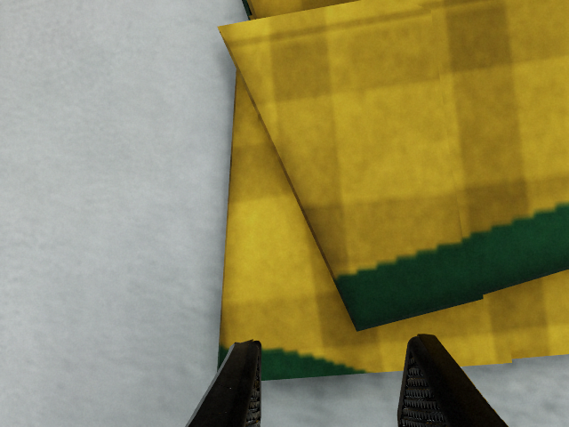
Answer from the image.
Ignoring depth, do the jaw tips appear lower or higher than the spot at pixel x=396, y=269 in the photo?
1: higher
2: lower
2: lower
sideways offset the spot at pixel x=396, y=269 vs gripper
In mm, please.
18 millimetres right.
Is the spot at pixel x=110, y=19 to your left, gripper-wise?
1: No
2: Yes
2: Yes
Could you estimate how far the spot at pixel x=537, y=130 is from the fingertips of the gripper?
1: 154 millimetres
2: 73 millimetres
2: 73 millimetres
